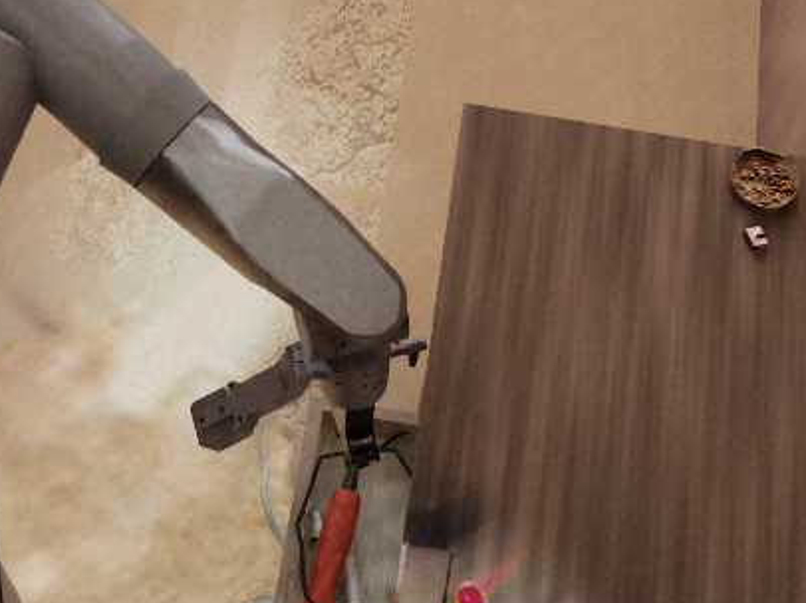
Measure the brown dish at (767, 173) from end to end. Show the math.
Physical span ≈ 7.6 cm
Edge pixels: (732, 165), (796, 197)
Span in the image = √((796 − 732)² + (197 − 165)²) = 72 px
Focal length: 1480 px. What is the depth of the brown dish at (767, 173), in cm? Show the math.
Depth = focal length × physical span / span in the image = 1480 × 7.6 / 72 = 156.2 cm
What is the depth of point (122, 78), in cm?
103.1
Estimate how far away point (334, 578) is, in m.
1.40
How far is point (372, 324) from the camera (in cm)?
105.8
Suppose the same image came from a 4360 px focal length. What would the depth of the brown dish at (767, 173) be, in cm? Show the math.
Depth = focal length × physical span / span in the image = 4360 × 7.6 / 72 = 460.2 cm
